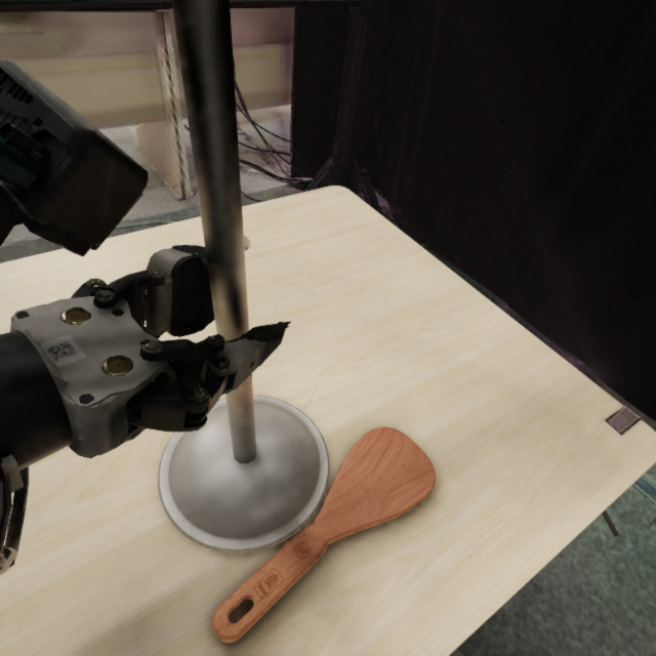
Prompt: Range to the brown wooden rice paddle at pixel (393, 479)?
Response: 0.394 m

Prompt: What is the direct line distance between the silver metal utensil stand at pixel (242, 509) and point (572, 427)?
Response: 0.343 m

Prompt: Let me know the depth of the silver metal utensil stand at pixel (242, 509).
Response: 0.357 m

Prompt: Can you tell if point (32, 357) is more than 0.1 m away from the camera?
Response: yes

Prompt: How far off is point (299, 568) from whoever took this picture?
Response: 0.333 m

